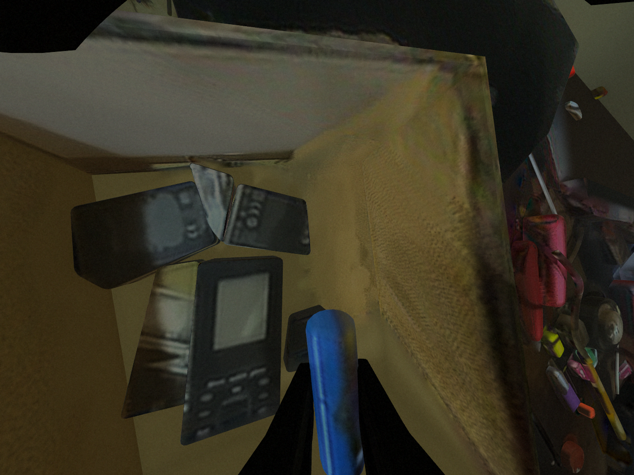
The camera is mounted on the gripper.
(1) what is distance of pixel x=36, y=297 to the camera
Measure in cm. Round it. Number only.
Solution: 9
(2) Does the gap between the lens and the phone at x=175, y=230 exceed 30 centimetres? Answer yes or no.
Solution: No
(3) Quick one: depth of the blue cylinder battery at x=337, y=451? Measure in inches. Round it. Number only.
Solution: 3
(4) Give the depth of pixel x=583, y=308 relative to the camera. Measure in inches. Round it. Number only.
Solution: 11
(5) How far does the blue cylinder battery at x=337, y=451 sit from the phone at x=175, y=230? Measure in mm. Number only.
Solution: 130
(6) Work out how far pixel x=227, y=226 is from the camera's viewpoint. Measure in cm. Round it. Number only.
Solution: 12
